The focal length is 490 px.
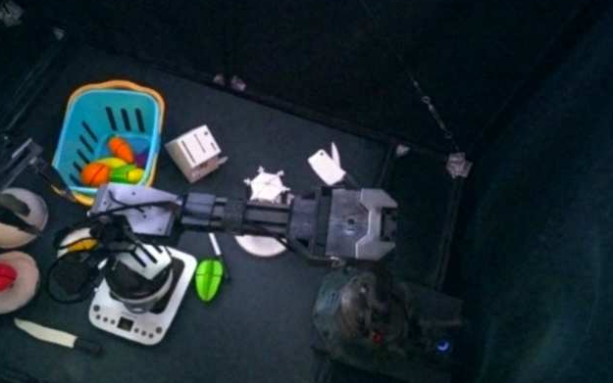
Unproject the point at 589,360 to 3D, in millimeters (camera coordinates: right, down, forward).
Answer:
(286, 171, 500)

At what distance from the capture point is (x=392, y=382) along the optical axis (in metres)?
0.96

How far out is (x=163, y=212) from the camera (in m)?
0.61

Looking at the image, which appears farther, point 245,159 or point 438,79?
point 245,159

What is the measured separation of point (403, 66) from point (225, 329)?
2.071 ft

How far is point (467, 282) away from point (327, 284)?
31.1 cm

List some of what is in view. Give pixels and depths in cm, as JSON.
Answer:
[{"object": "toy cleaver", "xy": [324, 169], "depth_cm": 113.8}, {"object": "toy pot", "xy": [162, 292], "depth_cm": 90.1}, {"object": "toy knife block", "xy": [184, 153], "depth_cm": 98.9}]

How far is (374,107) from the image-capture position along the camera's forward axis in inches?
44.20

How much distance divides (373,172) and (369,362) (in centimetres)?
43.4

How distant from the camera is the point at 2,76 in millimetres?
1164

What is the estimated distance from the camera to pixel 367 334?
2.881 ft

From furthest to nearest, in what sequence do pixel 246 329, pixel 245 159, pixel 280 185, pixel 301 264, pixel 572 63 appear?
pixel 245 159 > pixel 301 264 > pixel 246 329 > pixel 280 185 > pixel 572 63

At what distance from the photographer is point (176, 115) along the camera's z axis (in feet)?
3.84

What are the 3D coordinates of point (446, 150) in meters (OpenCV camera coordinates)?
(0.339, -0.100, 1.181)

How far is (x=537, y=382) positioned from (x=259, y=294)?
0.53 meters

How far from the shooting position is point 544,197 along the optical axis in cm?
74.9

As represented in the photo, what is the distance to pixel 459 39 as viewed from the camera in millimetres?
885

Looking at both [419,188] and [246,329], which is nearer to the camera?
[246,329]
